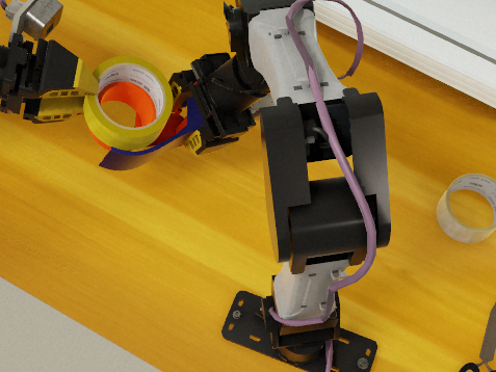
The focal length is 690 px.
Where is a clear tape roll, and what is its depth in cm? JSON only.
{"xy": [445, 214], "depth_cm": 93.4}
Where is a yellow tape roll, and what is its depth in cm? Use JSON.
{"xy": [114, 70], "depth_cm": 80.6}
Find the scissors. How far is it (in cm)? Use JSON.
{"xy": [494, 321], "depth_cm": 92.2}
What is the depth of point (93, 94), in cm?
78.0
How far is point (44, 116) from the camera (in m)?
0.82
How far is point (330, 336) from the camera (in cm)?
83.7
